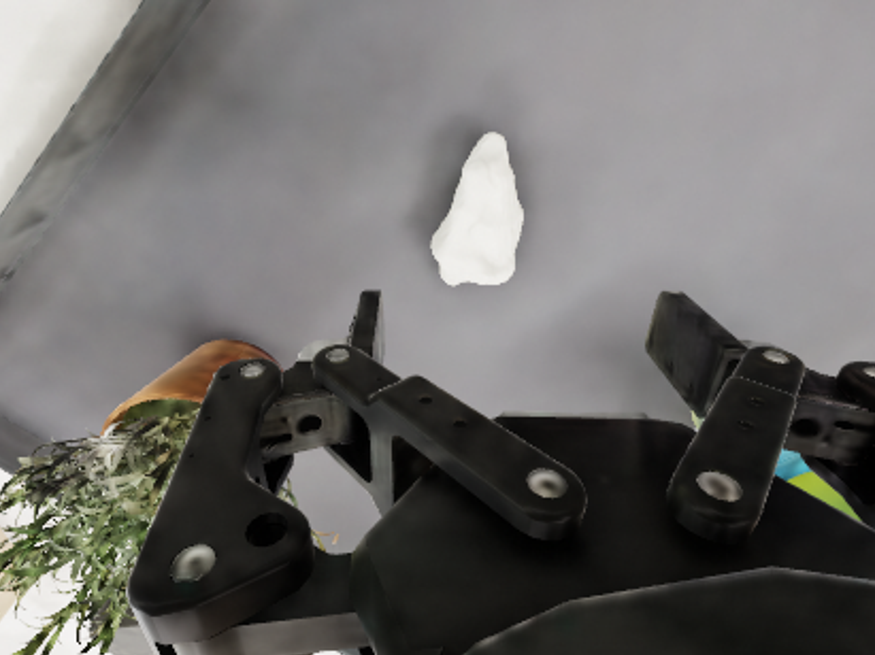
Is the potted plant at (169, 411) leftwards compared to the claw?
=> Yes
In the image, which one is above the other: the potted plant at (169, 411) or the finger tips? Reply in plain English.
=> In the image, the finger tips are above the potted plant at (169, 411).
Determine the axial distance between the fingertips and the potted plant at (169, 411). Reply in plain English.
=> 1.3 inches forward.
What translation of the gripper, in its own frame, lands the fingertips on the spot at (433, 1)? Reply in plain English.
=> Shift 1.0 inches to the left, 3.6 inches up and 3.7 inches forward.
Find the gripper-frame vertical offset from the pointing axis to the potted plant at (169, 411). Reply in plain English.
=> The TCP, moving up or down in the gripper's own frame to center on the potted plant at (169, 411), needs to go 2.9 inches down.
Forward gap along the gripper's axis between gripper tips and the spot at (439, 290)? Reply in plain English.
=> Still 3.8 inches.
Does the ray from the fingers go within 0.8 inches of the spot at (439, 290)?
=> No
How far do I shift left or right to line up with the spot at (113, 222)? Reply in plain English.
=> Probably 7.5 inches to the left.
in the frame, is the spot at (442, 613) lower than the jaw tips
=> Yes.
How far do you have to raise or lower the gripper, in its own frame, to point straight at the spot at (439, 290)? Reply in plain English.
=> In the end effector's frame, the vertical correction needed to align with the spot at (439, 290) is 1.6 inches down.
